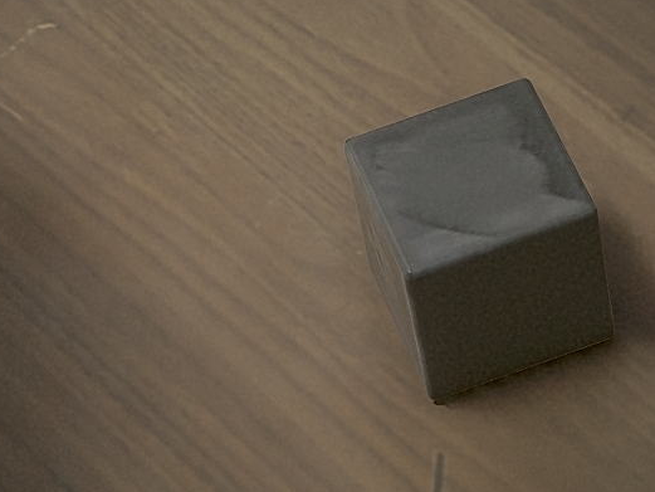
Measured in 3D, the distance from the dark gray block at [454, 228] to the point at [399, 318] is 4.6 centimetres.
The camera is separated from the dark gray block at [454, 228] by 100.1 centimetres.
The image puts the point at [399, 318] at a depth of 103.7 centimetres.
The point at [132, 8] is at a depth of 114.9 centimetres.
Along the camera's viewing axis, the point at [0, 34] is 115.0 centimetres out.
The z-distance from the camera to the point at [118, 6] is 115.0 centimetres.
The range from the camera to the point at [423, 191] is 101.1 centimetres.
